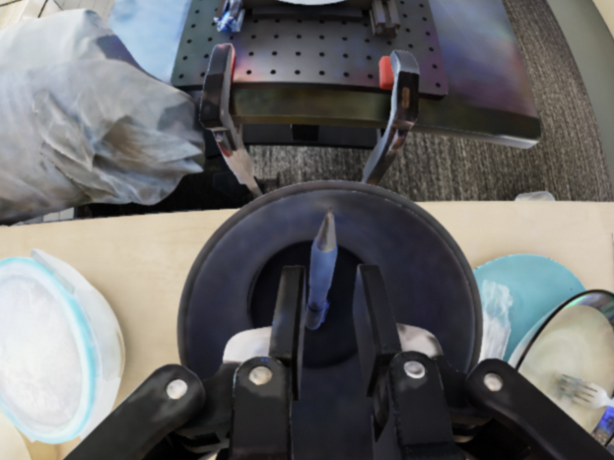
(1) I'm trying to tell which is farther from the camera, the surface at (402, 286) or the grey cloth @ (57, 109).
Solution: Out of the surface at (402, 286) and the grey cloth @ (57, 109), the one further from the camera is the grey cloth @ (57, 109).
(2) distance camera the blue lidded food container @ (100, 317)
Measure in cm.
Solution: The blue lidded food container @ (100, 317) lies at roughly 21.9 cm from the camera.
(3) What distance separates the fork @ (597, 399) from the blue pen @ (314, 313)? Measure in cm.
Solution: The real-world distance between the fork @ (597, 399) and the blue pen @ (314, 313) is approximately 31.0 cm.
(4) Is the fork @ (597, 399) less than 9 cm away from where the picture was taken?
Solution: Nope
